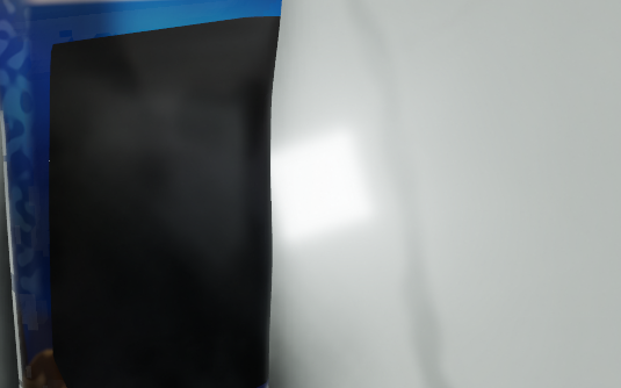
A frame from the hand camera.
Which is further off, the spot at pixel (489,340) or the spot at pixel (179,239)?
My answer is the spot at pixel (489,340).
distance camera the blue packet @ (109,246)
The camera is 5.8 in from the blue packet @ (109,246).
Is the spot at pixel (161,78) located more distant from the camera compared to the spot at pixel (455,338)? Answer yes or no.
no
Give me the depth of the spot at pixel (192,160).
Somewhere near 5.9 in.
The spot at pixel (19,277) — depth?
Roughly 5.8 in.
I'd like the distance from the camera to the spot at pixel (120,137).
Estimated at 5.8 in.
